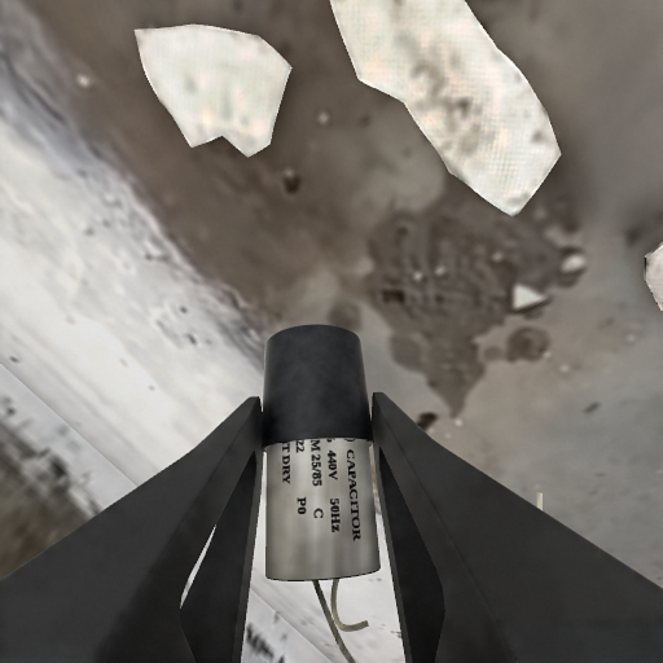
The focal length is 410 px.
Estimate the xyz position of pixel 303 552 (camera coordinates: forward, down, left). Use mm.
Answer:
(86, 47, 6)

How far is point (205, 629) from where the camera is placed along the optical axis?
0.082 m

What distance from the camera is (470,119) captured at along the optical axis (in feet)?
0.354

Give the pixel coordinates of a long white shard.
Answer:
[477, 114]

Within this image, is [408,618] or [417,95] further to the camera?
[417,95]

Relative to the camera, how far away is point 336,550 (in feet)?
0.283

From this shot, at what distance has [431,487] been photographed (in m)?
0.062

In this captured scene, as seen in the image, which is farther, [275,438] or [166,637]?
[275,438]

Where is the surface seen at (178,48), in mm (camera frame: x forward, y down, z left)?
(112, -78, 42)

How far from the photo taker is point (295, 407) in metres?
0.098

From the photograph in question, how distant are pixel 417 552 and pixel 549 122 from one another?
0.112 meters

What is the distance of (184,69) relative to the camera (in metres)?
0.114

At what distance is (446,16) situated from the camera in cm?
10.0

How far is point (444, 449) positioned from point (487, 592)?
0.033 metres

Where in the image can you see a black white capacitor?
(329,535)

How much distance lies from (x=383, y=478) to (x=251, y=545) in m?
0.035

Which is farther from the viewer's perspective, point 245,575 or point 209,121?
point 209,121

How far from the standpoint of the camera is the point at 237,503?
0.097 m

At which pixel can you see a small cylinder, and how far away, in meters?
[316,383], 0.100 meters
